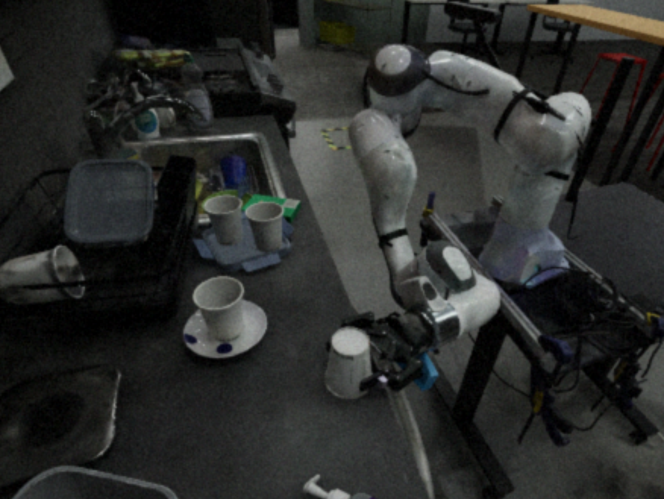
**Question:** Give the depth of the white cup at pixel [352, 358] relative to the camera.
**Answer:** 0.573 m

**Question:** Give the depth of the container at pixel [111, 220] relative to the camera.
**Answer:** 0.853 m

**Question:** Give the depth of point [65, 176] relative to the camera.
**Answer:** 1.196 m

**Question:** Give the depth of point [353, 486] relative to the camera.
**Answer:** 0.505 m

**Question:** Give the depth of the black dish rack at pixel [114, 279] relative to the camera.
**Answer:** 0.666 m

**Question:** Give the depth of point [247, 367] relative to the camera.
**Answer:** 0.669 m

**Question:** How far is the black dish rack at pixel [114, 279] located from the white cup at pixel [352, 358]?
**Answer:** 0.394 m

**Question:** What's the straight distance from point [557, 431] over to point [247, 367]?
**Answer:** 0.601 m

